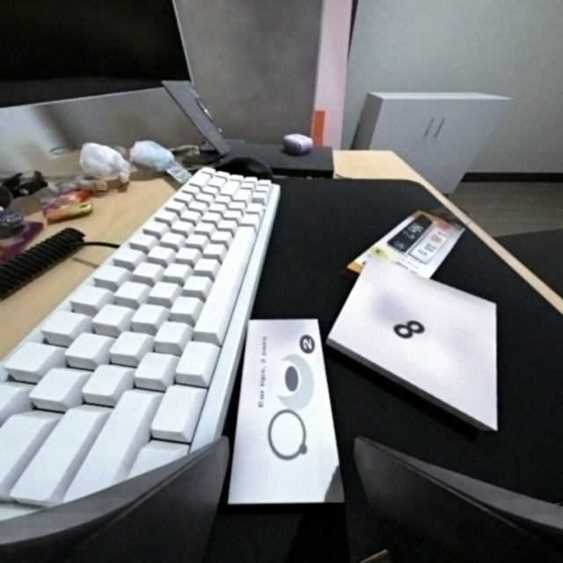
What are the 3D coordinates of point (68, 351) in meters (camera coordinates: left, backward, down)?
(0.111, -0.101, 0.036)

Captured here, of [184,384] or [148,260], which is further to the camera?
[148,260]

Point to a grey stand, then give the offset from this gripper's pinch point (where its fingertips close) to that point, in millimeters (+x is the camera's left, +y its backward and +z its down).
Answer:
[189,106], offset (170, -259, -389)

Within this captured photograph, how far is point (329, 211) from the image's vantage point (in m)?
0.268

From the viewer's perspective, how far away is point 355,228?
9.49 inches

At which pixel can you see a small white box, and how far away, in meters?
(276, 468), 0.088 meters

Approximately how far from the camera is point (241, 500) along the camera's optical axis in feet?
0.266

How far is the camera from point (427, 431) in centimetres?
10.9

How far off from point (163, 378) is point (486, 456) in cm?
17.3

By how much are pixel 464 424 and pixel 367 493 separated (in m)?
0.078

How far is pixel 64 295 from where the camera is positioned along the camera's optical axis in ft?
0.582

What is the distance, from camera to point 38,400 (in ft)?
0.289

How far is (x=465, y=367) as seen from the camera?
117 millimetres

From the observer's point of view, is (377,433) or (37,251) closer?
(377,433)

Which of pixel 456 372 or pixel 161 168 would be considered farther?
pixel 161 168

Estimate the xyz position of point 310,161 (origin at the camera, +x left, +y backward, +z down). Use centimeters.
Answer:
(-5.6, -37.2, -23.0)

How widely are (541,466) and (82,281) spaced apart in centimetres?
35.1

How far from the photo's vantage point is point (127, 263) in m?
0.143

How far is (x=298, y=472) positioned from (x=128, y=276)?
0.157 m
